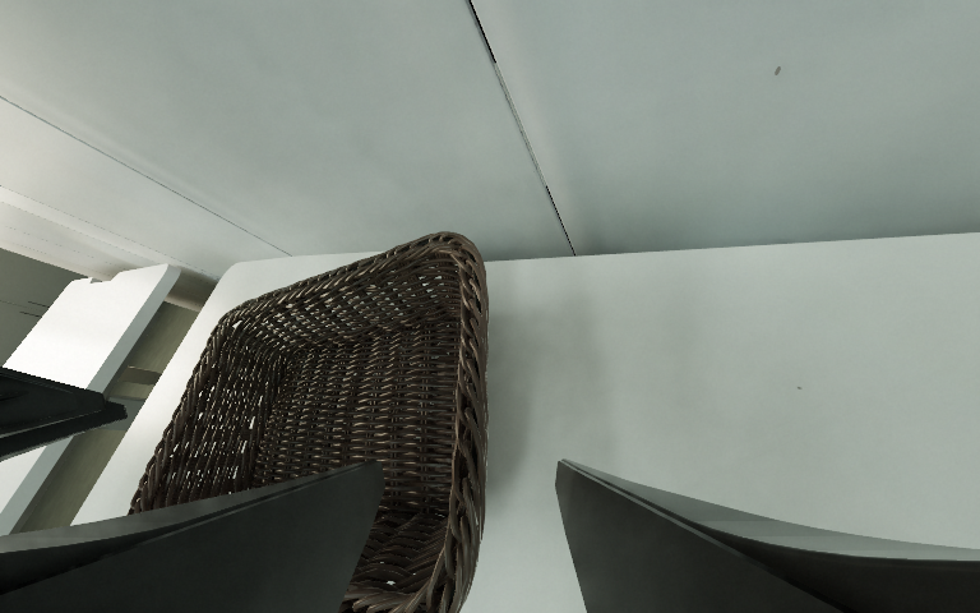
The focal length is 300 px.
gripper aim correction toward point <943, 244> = 0.212 meters right, 0.058 meters up
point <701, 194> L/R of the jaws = right
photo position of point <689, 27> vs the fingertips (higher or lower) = higher
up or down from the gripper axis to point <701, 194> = up
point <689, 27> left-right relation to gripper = right
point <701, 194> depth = 0.188 meters
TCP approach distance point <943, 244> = 0.069 meters
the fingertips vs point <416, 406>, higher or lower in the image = lower
